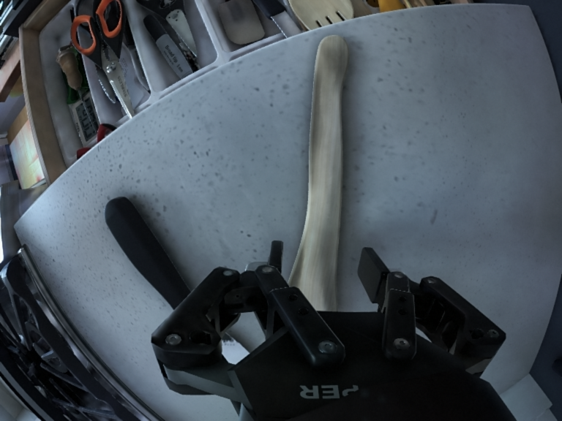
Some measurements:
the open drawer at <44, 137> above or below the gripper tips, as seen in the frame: Above.
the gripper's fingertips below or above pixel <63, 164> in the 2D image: Below.
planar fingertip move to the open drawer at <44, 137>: Left by 379 mm, up by 112 mm.
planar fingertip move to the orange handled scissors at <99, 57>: Left by 266 mm, up by 205 mm.
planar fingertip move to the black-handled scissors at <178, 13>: Left by 168 mm, up by 262 mm.
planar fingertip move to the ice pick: Left by 343 mm, up by 196 mm.
